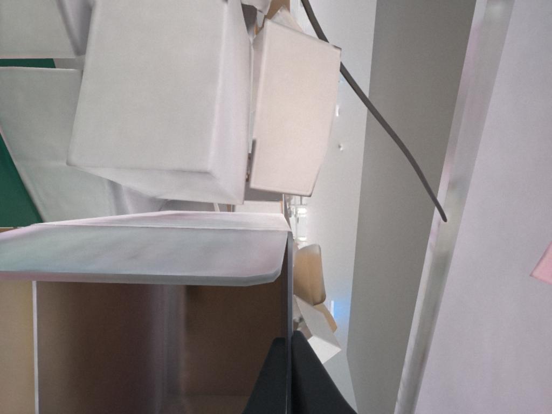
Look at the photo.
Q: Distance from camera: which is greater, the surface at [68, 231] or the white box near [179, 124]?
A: white box near [179, 124]
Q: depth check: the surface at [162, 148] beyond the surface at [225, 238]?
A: yes
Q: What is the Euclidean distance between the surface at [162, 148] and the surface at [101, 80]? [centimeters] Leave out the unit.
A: 5.4
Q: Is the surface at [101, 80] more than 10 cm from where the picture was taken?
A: yes
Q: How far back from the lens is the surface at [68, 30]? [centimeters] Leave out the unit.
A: 17.7
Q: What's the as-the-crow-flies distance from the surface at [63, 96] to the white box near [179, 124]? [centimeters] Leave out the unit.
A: 8.3
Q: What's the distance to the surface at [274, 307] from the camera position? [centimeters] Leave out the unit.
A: 18.3
